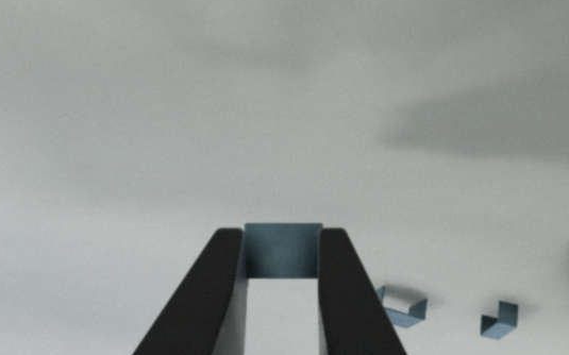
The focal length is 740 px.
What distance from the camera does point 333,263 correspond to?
105 millimetres

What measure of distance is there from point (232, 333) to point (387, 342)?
23 millimetres

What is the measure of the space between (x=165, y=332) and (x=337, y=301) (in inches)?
0.90

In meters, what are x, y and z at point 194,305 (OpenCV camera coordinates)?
(-0.012, 0.017, 0.099)

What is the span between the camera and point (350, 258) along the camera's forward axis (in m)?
0.106

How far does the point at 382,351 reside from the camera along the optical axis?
0.298 ft

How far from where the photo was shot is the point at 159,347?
9.3cm

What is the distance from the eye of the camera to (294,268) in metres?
0.117

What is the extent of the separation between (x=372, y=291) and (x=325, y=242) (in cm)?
1.2

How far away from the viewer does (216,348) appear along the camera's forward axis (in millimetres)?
95

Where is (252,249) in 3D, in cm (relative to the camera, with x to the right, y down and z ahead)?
(-0.5, 1.2, 11.8)

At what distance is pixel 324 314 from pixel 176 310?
2.0 cm

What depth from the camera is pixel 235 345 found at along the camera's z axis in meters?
0.107

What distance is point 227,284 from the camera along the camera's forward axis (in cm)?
10.2

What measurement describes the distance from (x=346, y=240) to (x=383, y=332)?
0.019m

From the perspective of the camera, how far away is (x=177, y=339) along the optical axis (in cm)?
9.4

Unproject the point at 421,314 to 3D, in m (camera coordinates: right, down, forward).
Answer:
(0.036, 0.036, 0.190)
